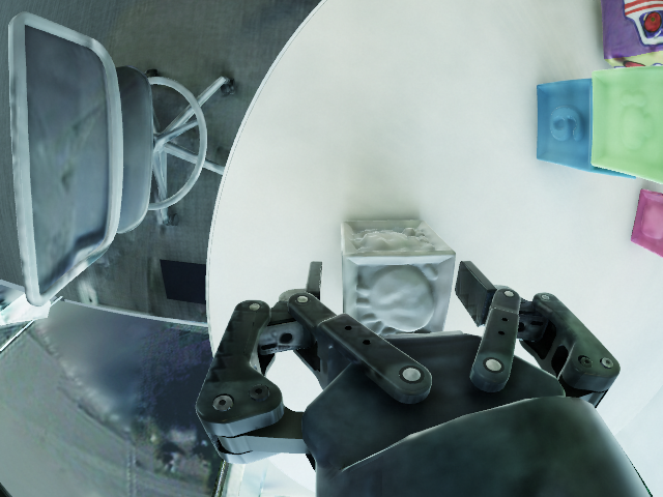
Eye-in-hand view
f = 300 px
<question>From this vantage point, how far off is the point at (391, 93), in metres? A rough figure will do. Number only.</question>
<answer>0.16</answer>
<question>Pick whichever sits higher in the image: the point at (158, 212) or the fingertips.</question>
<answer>the point at (158, 212)</answer>
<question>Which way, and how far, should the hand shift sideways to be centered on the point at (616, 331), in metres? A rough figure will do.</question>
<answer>right 0.31</answer>
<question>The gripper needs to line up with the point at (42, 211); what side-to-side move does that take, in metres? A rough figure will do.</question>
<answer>left 0.43</answer>
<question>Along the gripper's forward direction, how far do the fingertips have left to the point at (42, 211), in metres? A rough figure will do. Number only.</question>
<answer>0.11</answer>
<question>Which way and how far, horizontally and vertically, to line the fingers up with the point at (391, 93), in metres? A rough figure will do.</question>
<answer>right 0.00; up 0.10</answer>
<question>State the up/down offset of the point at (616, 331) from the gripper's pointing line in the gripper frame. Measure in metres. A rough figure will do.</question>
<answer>down 0.10</answer>
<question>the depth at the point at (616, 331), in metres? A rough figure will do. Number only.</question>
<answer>0.23</answer>
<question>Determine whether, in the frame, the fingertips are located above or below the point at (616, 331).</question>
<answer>above</answer>
